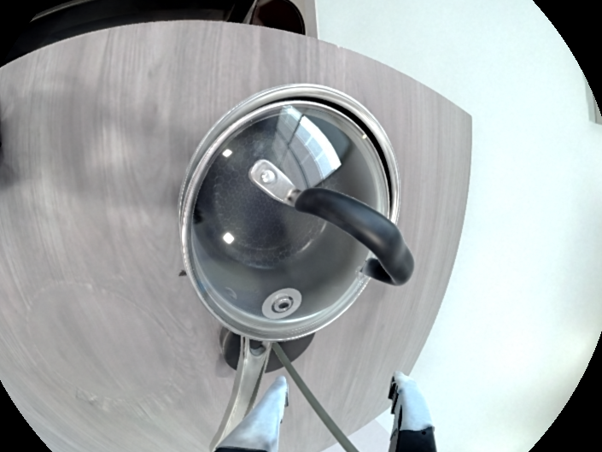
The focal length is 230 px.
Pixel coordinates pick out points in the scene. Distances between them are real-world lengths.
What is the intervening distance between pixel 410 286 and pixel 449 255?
0.575ft

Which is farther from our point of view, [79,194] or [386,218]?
[79,194]

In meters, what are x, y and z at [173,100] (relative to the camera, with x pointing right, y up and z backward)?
(-0.097, 0.097, -0.137)

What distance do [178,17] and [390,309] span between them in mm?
1183

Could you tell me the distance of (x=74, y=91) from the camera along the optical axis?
89 millimetres

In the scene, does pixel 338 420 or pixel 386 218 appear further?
pixel 338 420

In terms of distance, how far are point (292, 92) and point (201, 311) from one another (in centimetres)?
20.3

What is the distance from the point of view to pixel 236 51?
0.482 feet

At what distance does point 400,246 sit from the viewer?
79mm

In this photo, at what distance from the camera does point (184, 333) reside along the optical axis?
0.638 feet

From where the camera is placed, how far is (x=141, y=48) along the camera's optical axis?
0.107 meters

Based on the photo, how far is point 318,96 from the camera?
0.112m

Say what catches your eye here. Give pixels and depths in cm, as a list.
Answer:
- glass lid [299, 261]: 10.7 cm

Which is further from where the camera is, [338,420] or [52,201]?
[338,420]

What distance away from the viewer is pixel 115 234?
5.54 inches

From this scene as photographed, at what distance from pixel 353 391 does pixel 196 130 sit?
598mm

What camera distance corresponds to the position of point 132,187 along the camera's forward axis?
0.460 ft

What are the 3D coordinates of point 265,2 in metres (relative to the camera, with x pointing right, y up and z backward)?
(-0.129, 0.895, -0.585)
